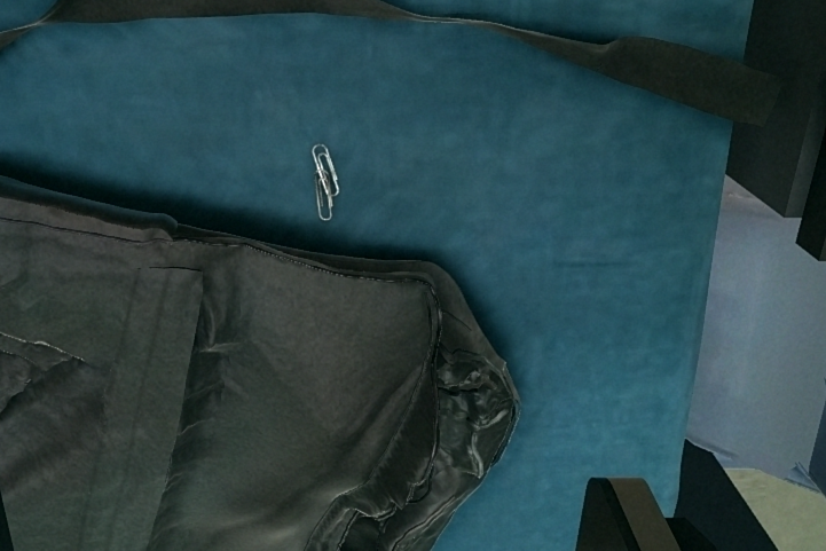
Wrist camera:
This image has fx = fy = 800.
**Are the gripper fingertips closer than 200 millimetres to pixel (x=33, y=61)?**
No

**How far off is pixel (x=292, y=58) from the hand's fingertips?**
299 millimetres

